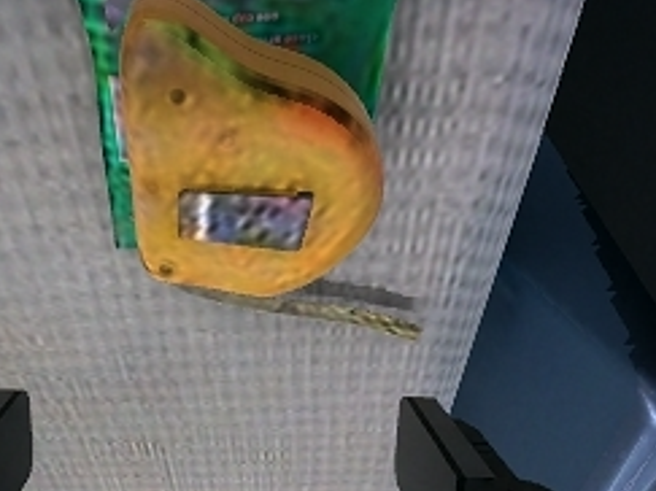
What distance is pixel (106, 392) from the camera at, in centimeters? It's roughly 27.6cm from the lens.
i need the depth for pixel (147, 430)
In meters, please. Close to 0.298m.
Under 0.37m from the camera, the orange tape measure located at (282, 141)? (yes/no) yes
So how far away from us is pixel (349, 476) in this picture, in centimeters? About 33.8cm.
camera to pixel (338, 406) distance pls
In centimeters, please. That's 29.6cm.
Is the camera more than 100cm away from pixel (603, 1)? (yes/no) no
